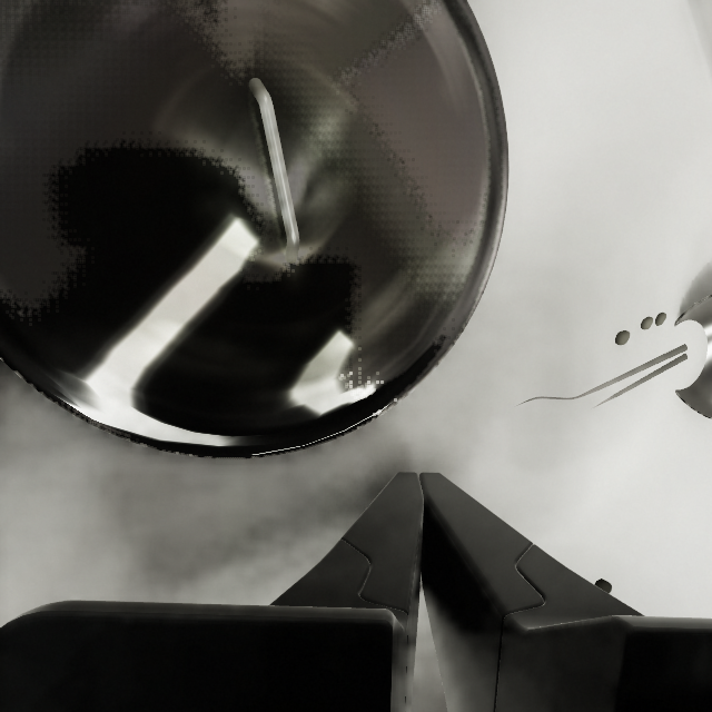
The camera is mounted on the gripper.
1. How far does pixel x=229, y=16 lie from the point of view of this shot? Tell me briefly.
Depth: 0.079 meters.
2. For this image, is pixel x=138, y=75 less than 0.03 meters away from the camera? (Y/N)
N
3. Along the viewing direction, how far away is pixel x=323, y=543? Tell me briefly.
0.109 meters from the camera.
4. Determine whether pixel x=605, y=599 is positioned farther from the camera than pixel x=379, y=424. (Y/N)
N
